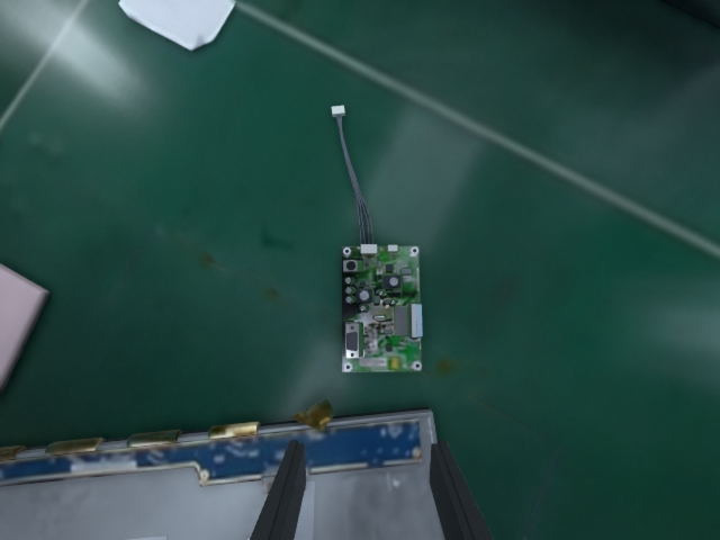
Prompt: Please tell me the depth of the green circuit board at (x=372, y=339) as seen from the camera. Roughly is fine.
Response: 21 centimetres

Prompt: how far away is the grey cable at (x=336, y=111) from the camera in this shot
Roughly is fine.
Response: 22 centimetres

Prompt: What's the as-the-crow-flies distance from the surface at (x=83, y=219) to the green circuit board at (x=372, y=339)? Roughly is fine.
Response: 30 centimetres

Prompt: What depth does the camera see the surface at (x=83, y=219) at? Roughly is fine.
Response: 22 centimetres

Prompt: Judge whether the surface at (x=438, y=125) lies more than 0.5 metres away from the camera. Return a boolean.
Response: false

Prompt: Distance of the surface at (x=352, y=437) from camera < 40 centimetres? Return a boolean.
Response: true

